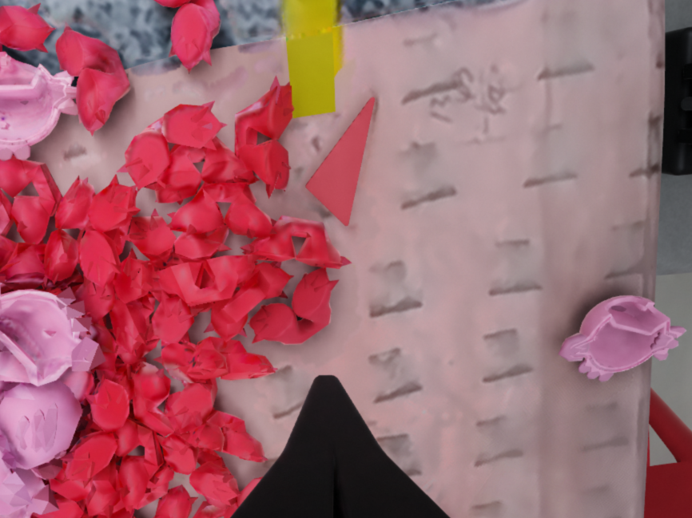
Work out how much the end effector should move sideways and vertically to point at the red triangular plate.
Right 0.7 cm; up 2.0 cm

Hey, is the surface at (336, 310) within 10 cm of your fingertips right now? Return a boolean.
True

Along the approach vector, what's the offset from the TCP to the red triangular plate?
7.7 cm

